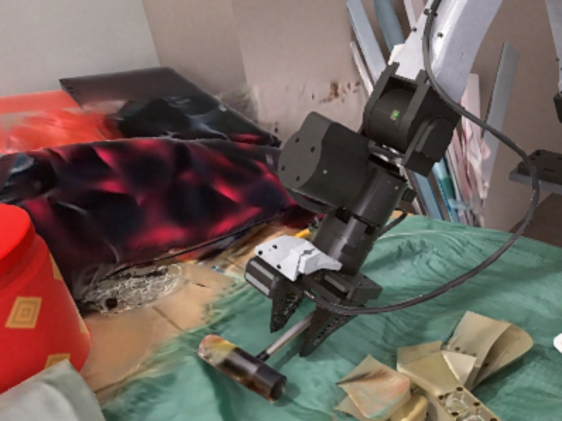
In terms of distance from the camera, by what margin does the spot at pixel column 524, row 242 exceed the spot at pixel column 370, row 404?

Around 21.3 centimeters, I think.

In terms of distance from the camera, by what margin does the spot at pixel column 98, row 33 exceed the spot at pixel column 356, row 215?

Around 53.1 centimeters, I think.

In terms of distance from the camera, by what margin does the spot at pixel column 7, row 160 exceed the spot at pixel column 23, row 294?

Around 18.6 centimeters, I think.

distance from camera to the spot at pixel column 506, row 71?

Close to 131.7 centimeters.

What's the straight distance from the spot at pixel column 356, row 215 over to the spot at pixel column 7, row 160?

Estimated: 47.3 centimeters.

